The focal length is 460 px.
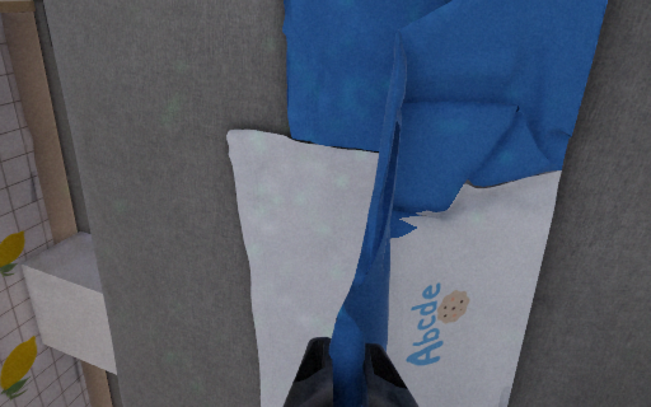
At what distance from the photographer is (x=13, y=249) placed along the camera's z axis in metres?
0.872

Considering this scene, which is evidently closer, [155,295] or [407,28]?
[407,28]

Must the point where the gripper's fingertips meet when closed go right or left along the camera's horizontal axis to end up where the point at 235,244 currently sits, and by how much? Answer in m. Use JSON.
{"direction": "left", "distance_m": 0.075}

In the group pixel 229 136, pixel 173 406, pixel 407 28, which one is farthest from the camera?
pixel 173 406

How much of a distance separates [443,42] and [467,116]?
0.119 ft

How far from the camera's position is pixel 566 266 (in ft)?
0.934

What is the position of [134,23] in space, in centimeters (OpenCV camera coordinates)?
(-13.5, -12.7, 32.1)

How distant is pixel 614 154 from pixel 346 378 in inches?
8.68

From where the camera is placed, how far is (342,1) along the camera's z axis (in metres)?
0.253

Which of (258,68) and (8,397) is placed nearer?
(258,68)

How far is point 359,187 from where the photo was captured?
29.2 centimetres

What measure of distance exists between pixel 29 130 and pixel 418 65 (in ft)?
2.920

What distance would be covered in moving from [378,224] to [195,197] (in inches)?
9.78

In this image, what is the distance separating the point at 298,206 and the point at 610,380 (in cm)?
25.1

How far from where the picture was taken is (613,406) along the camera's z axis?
33.1 centimetres

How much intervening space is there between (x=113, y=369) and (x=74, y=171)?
0.411 m

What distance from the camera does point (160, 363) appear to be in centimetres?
47.6

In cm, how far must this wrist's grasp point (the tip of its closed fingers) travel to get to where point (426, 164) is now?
11.8

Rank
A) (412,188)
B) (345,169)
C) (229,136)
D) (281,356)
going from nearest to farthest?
(412,188) < (345,169) < (229,136) < (281,356)

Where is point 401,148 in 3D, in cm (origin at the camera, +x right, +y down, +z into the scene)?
(3.4, -2.5, 20.4)

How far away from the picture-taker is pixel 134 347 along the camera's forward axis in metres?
0.497

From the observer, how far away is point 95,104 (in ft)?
1.228

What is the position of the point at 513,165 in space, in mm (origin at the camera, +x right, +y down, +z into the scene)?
(95, -19, 230)

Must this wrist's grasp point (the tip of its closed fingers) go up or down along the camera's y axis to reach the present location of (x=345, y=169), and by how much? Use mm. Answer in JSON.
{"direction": "up", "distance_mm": 67}

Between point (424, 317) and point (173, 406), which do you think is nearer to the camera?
point (424, 317)

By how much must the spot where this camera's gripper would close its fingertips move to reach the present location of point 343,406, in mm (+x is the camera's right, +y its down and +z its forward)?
(-1, 3, -15)

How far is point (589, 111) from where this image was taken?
0.244 m
